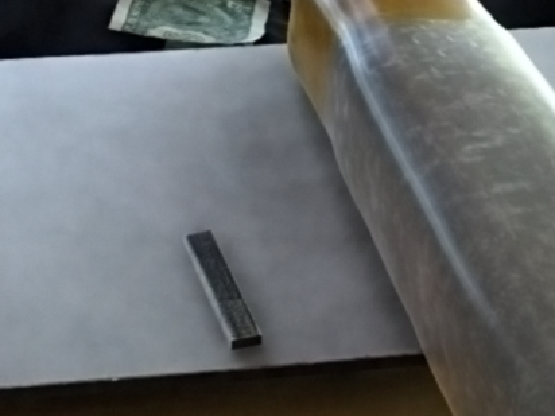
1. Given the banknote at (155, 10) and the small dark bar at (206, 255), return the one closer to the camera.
small dark bar
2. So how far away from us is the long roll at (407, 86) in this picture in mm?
483
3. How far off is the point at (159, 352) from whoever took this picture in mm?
463
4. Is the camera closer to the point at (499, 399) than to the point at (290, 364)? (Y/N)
Y
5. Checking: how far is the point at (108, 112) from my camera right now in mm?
575
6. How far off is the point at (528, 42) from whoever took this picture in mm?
628
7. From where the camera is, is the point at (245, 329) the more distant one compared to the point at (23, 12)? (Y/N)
N
